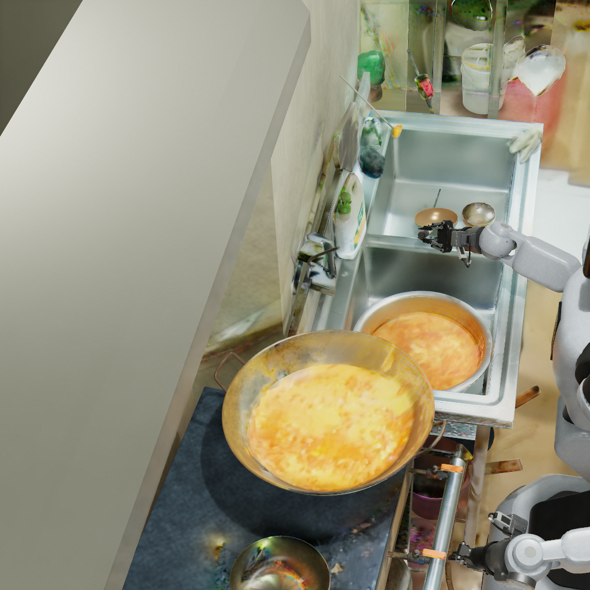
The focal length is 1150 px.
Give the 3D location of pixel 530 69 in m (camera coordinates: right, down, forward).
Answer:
(0.935, -0.894, 4.572)

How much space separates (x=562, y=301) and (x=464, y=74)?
249.7cm

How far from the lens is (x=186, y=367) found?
1.629 meters

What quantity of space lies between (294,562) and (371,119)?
1669mm

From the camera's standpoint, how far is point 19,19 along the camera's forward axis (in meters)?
1.638

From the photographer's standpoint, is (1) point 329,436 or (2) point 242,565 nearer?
(2) point 242,565

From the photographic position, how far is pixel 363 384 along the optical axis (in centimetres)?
288.0

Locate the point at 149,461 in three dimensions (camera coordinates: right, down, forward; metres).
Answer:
(-0.189, 0.216, 1.502)

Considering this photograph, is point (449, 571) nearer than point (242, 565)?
No

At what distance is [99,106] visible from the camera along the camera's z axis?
5.342ft

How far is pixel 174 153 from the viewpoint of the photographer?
1.738 metres

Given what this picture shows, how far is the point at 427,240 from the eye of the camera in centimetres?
331.3

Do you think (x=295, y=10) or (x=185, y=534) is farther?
(x=185, y=534)

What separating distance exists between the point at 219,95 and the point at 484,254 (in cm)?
141.1

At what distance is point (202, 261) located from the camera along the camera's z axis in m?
1.717

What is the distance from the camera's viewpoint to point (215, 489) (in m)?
2.775

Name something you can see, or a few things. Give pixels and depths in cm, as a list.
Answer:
- long metal rod (451, 489): 282.7 cm
- dark scourer (368, 159): 360.0 cm
- large wok (359, 385): 288.0 cm

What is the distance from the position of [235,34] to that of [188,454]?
1.223 meters
